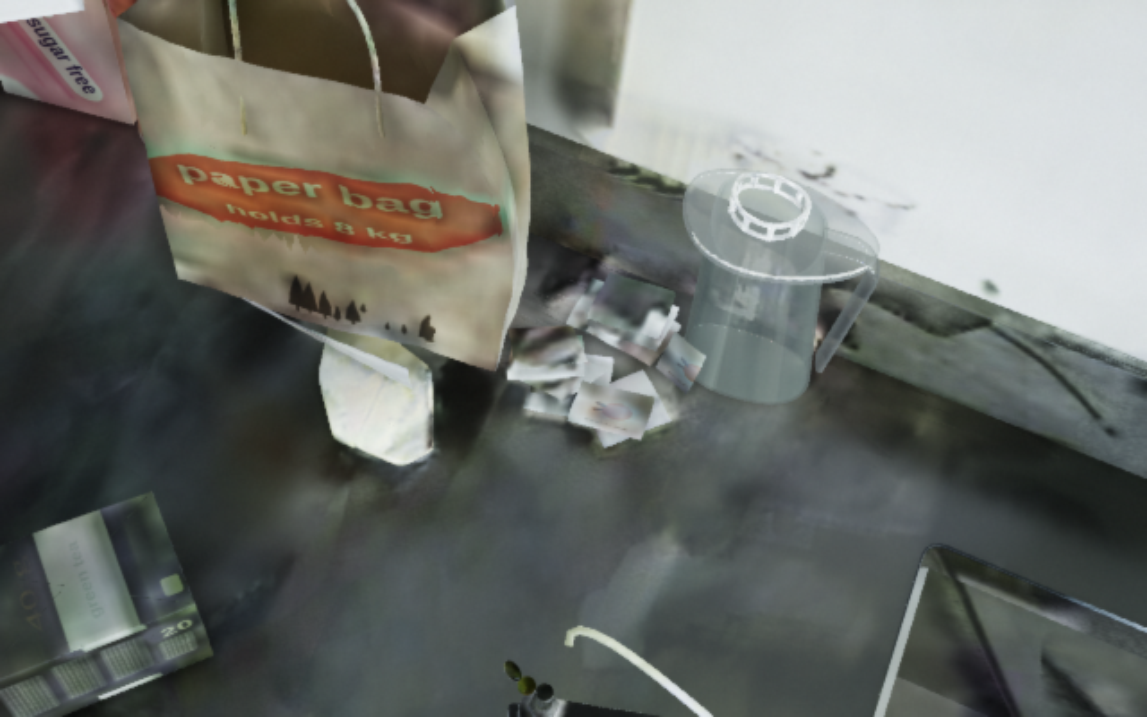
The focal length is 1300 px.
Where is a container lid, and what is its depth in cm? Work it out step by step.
Position in the image: (719, 221)
Opposite edges: (682, 206), (878, 255)
Size in the image = sqrt((878 - 682)**2 + (255 - 206)**2) = 202 px
Actual size ~ 13.4 cm
Depth = focal length * actual size / size in the image = 1300 * 13.4 / 202 = 86.2 cm
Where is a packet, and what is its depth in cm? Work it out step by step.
Position in the image: (543, 343)
Opposite edges: (512, 349), (580, 342)
Size in the image = sqrt((580 - 512)**2 + (349 - 342)**2) = 68 px
Actual size ~ 5.3 cm
Depth = focal length * actual size / size in the image = 1300 * 5.3 / 68 = 101.3 cm
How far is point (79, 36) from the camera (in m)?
1.045
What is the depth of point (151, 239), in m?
1.047
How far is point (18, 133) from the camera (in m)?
1.098
